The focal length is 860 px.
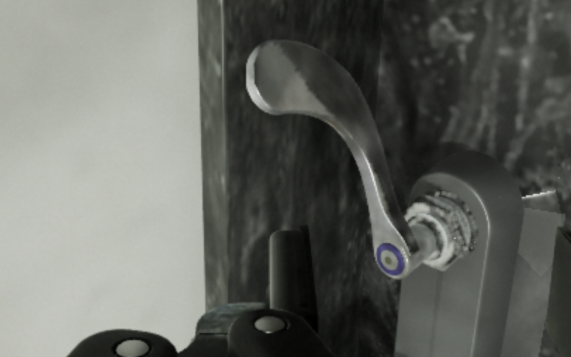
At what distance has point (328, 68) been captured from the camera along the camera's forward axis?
0.337 m

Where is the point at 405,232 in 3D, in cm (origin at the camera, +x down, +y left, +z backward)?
(2.2, -5.0, -35.4)

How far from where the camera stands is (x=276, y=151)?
14.86 inches

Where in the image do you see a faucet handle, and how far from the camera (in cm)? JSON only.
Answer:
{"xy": [283, 80], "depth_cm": 32.1}

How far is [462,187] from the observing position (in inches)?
14.60

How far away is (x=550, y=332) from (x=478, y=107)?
0.728ft

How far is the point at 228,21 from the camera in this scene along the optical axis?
12.97 inches

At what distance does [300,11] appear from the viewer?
35.7 cm

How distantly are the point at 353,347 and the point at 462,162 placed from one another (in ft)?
0.505

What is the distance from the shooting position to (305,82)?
329 mm

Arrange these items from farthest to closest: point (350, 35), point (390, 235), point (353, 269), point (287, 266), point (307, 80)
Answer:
1. point (353, 269)
2. point (350, 35)
3. point (390, 235)
4. point (307, 80)
5. point (287, 266)

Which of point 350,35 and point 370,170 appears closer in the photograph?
point 370,170

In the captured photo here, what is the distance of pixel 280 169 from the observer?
1.260 feet

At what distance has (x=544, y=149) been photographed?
364 mm

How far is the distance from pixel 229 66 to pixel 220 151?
37 millimetres

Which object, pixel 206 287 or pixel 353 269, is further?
pixel 353 269

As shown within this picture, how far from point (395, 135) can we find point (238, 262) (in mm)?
102

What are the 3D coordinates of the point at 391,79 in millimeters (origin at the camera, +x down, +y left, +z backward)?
(-48, -51, -410)
